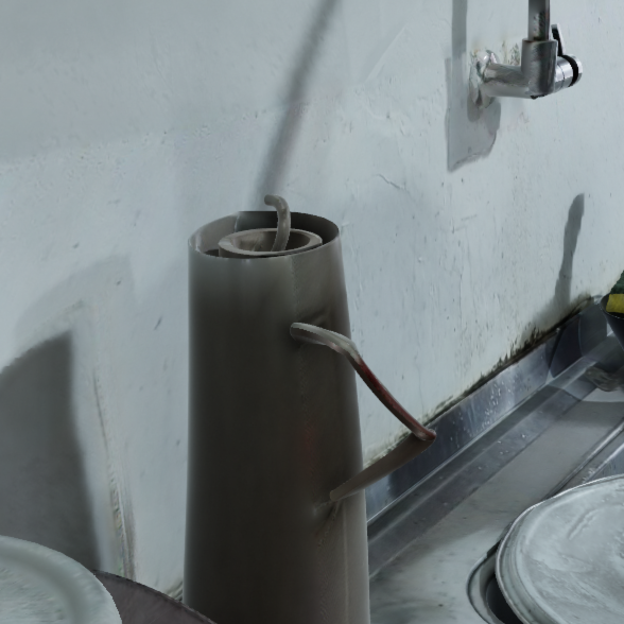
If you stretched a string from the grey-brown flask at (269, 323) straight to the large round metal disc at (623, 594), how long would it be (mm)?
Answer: Roughly 397 millimetres
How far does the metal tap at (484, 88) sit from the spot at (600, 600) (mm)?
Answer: Roughly 393 millimetres
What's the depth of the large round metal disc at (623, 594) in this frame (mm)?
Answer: Roughly 881 millimetres
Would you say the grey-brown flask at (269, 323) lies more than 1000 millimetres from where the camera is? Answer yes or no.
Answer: No
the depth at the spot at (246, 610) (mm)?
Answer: Roughly 649 millimetres
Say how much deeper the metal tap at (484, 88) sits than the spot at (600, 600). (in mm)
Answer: Roughly 144 millimetres
